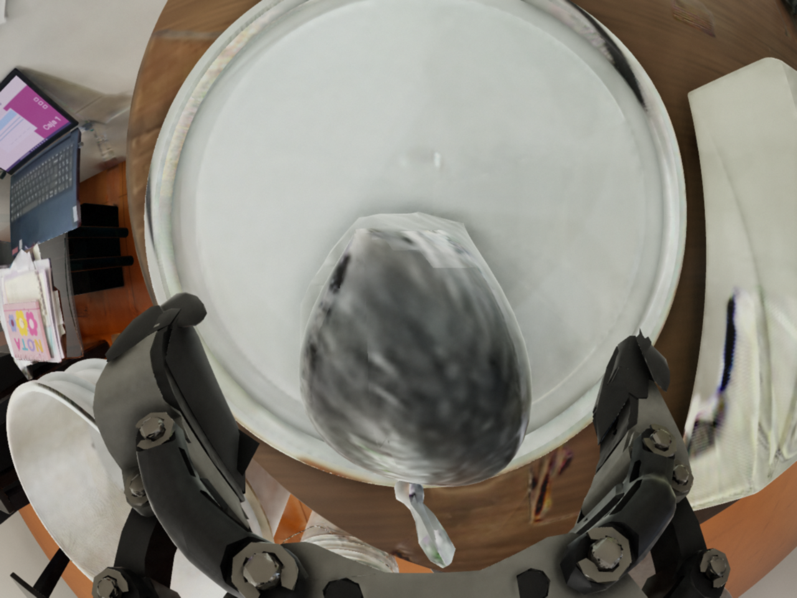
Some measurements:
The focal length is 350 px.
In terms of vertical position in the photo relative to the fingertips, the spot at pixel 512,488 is further down.
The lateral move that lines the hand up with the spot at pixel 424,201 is 0.7 centimeters right.
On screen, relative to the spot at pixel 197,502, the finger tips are higher.
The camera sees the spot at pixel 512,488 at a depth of 19.4 centimeters.
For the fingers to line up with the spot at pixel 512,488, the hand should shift 6.7 centimeters right.
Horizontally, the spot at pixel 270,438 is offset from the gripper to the left.
